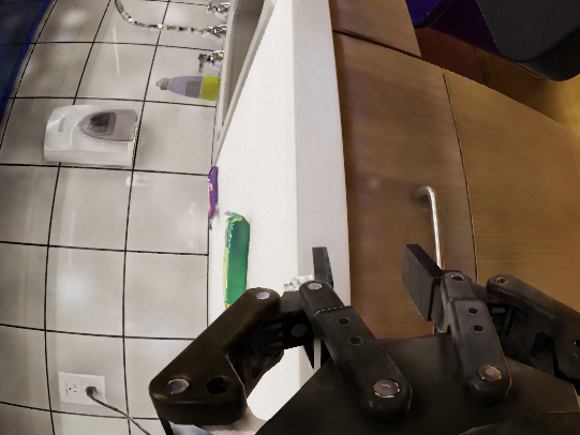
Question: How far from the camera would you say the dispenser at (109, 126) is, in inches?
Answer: Roughly 27.2 in.

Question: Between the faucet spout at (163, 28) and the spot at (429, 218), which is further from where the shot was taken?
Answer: The faucet spout at (163, 28), by depth.

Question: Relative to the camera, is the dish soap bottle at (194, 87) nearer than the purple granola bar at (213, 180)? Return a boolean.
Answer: False

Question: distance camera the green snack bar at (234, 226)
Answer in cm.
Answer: It's about 34.3 cm away.

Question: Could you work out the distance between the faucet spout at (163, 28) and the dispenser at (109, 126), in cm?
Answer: The distance is about 34.8 cm.

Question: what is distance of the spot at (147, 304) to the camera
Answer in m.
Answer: 0.736 m from the camera.

